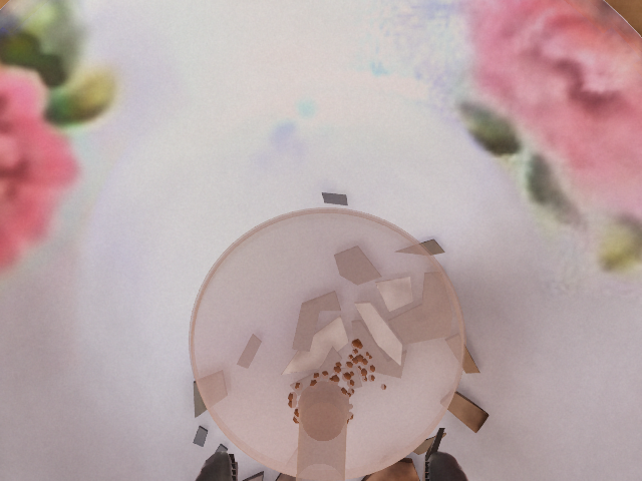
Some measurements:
> from the fingertips, is the spot at column 573, row 198 under 170 millimetres away
(Y/N)
Y.
> how far do I still have to push forward to be even with the container seen at column 291, row 307
Give it in mm. Tell me briefly.
Around 58 millimetres forward.
> Robot self-check: advance 40 millimetres in gripper direction; still short of the spot at column 141, row 468? (Y/N)
Y.
> I need to line up with the container seen at column 291, row 307. How far sideways (mm)? Tell me briefly.
Maybe 11 millimetres to the left.
> Does reaching the spot at column 141, row 468 mean moving the hand left or right? Tell me briefly.
Left, as far as I can tell.
> fingertips to the spot at column 522, row 253, forward component along the gripper's pointing direction only (mm)? Tell me briefly.
About 87 millimetres, forward only.
> To get my fingers lined up with the spot at column 522, row 253, which way and how far do I move sideways (mm)? Tell me briefly.
Approximately 47 millimetres to the right.
